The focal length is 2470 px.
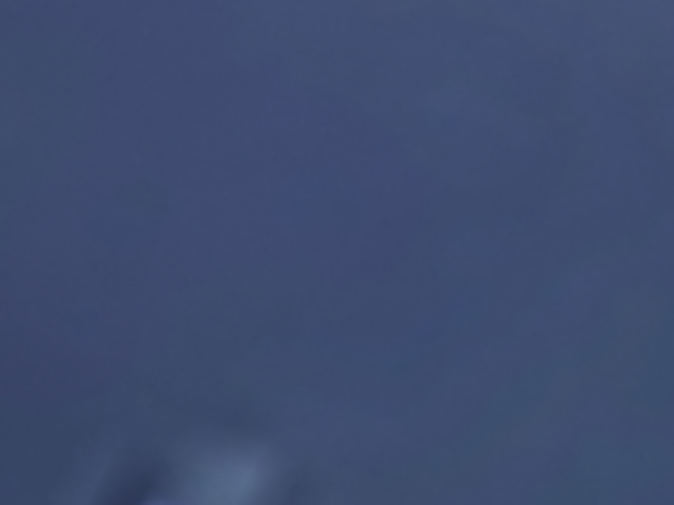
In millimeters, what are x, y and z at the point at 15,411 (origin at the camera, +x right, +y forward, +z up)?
(-37, 287, -18)

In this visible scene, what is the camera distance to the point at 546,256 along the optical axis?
276mm

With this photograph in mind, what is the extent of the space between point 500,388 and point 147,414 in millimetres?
41

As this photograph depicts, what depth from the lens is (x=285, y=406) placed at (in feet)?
0.91

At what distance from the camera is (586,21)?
0.29m

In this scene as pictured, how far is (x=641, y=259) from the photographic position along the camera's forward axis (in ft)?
0.89

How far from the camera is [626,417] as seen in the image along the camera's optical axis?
0.863 feet

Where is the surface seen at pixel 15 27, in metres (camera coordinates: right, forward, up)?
(-0.040, 0.315, 0.028)

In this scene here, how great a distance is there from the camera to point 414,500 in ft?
0.87

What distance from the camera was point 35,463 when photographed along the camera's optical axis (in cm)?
28.2

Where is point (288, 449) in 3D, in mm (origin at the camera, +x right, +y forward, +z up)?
(-5, 273, -22)

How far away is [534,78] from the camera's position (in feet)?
0.94

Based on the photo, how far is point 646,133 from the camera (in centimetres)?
28.0
